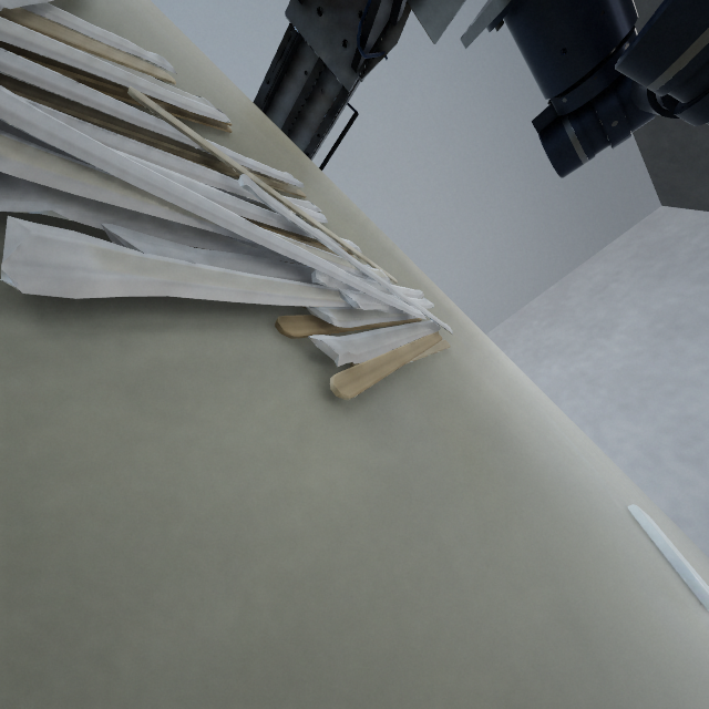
Could you estimate how far the surface at (656, 23) is from the camera (m)? Round it. Just the number.
Answer: 0.16
In terms of depth, which comes first from the camera: the surface at (597, 9) or the wrapped stick at (30, 269)?
Answer: wrapped stick at (30, 269)
Is the surface at (332, 8) more than 0.96m from where the picture was taken?
Answer: no
How far away does the bare stick at (204, 144) sit from the point where this was shot (m)? Round it. Just the number.
Answer: 0.09
Which has the lower depth value, the surface at (666, 7) or the surface at (387, 6)?
Answer: surface at (666, 7)
Need the closer of the surface at (53, 166) and the surface at (133, 115) to the camera.
Answer: surface at (53, 166)
